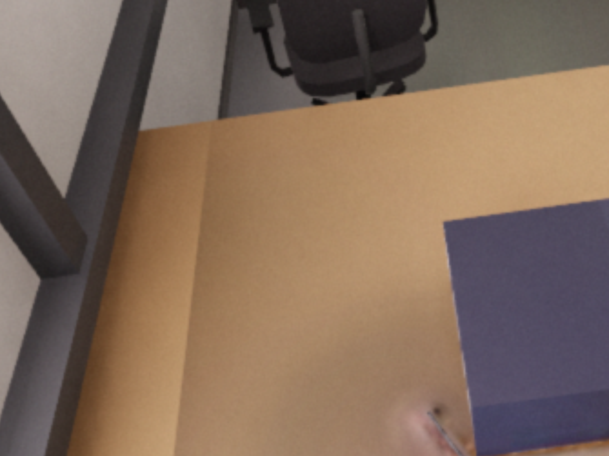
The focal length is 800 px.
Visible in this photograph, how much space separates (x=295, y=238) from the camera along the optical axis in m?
1.84

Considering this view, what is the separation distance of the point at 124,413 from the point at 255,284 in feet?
1.23

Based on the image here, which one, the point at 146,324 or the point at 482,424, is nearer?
the point at 482,424

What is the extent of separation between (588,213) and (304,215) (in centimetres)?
67.4

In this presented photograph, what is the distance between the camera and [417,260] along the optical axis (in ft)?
5.63

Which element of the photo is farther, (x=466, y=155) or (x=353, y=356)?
(x=466, y=155)

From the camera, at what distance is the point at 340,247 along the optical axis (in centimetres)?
178.9

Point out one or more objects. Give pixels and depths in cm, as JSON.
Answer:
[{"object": "dark blue box", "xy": [544, 306], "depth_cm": 135.5}]

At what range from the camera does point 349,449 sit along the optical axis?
4.722 feet

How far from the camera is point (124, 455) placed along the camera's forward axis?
1540mm

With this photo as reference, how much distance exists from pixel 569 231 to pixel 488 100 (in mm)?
670

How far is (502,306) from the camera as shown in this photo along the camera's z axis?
4.510ft

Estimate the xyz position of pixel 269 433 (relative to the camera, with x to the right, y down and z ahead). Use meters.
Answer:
(-0.063, 0.382, 1.501)

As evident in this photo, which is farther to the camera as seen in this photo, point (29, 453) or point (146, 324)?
point (146, 324)

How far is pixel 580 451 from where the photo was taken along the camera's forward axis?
1333 millimetres

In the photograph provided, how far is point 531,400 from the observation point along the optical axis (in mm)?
1238

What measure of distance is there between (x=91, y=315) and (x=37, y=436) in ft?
0.99

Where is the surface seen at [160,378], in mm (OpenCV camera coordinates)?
(-284, 302, 1646)
